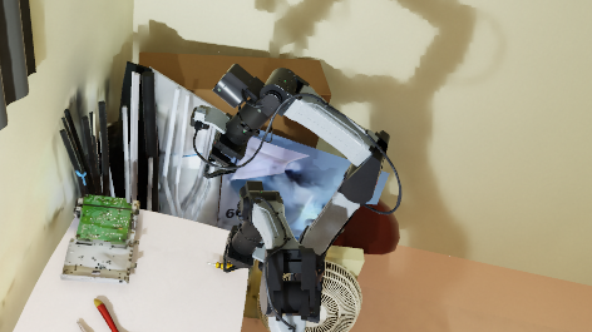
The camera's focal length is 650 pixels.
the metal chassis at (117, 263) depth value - 154cm
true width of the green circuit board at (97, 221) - 12cm
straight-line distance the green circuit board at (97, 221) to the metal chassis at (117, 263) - 13cm
